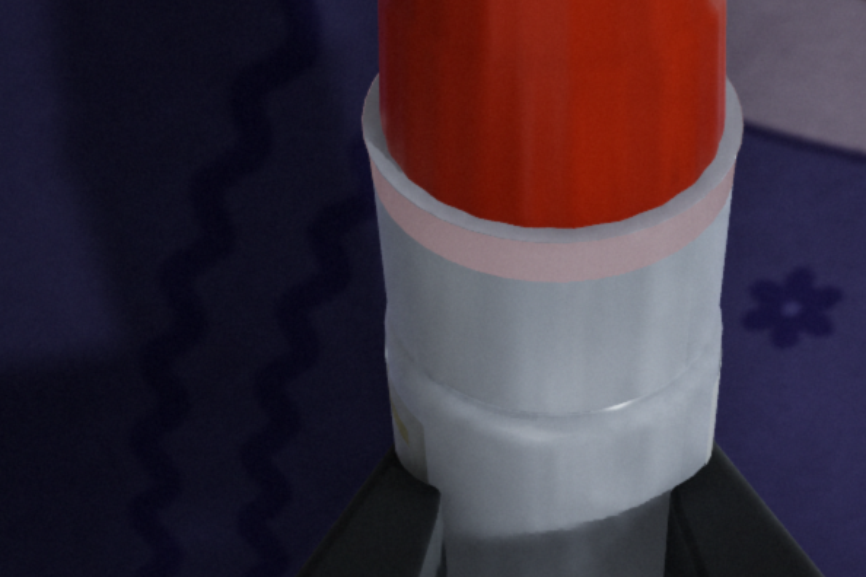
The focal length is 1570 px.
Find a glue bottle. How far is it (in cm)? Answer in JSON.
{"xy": [566, 348], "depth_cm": 8.4}
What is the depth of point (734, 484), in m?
0.10
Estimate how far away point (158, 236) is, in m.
0.14
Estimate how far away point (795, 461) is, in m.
0.16
